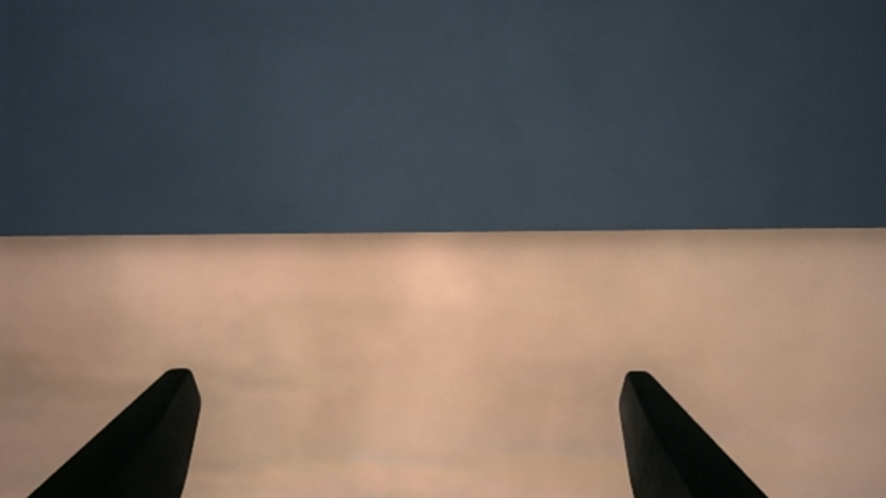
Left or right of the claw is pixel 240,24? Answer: left
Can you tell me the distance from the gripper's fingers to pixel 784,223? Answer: 9.5cm
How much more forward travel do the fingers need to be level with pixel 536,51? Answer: 5.1cm
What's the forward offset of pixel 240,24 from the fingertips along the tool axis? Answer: 5.3cm
